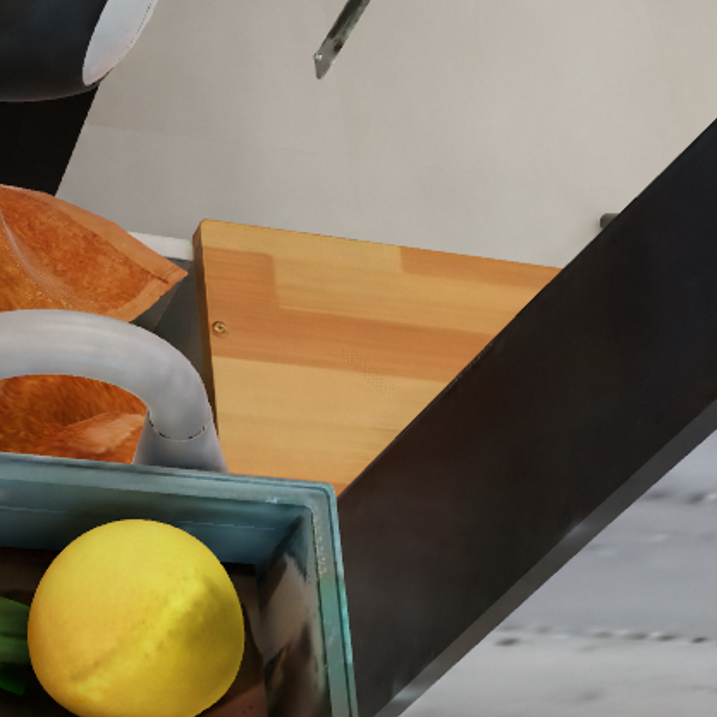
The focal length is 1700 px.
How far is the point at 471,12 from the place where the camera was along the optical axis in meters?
1.865

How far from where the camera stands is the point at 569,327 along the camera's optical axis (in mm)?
495

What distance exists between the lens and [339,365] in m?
0.809

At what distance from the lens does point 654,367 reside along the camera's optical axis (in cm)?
45.4

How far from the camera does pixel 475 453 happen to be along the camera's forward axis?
21.14 inches

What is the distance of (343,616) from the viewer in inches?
21.14

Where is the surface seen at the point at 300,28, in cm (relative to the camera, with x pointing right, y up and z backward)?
(-6.1, 32.9, -175.2)

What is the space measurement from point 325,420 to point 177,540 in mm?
284

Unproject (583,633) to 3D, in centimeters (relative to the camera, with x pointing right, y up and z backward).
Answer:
(8.3, -10.2, -63.8)

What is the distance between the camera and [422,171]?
1.718 meters

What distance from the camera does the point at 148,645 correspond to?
486mm

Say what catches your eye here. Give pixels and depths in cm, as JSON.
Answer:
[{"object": "yellow ball", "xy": [169, 652], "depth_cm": 48.8}, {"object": "grey faucet spout", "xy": [148, 368], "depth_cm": 50.4}]
